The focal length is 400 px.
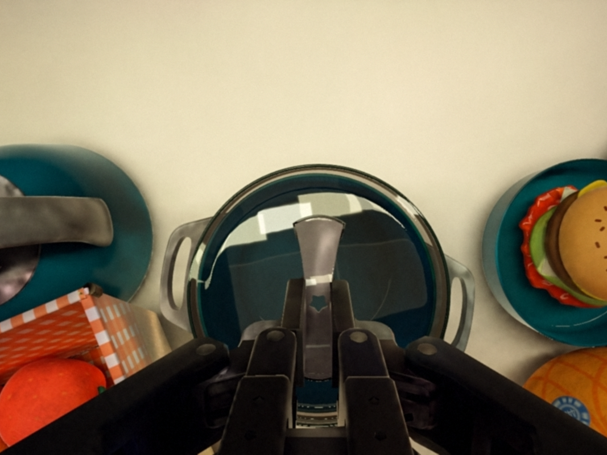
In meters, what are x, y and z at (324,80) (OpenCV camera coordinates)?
(0.015, -0.100, 0.271)

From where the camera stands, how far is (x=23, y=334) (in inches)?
7.45

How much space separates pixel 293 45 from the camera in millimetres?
272

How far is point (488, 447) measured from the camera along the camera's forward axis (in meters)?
0.091

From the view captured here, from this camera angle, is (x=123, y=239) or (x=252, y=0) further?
(x=252, y=0)

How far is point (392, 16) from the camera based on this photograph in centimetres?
26.9

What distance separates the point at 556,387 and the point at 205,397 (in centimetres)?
20.3

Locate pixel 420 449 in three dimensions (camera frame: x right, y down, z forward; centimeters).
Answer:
(7.9, 14.9, 26.7)

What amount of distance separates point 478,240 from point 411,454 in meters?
0.219

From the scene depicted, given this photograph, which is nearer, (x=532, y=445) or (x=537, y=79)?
(x=532, y=445)

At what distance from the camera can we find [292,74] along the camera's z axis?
0.893 ft

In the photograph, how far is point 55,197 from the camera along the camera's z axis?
0.192 m

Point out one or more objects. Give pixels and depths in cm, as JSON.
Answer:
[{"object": "toy hamburger", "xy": [588, 237], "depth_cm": 20.1}]

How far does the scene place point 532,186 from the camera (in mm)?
262

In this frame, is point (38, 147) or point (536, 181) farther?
point (536, 181)

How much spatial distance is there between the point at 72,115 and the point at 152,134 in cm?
5.6

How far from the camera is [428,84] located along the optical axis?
268 mm

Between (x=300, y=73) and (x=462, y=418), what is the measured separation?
232 millimetres
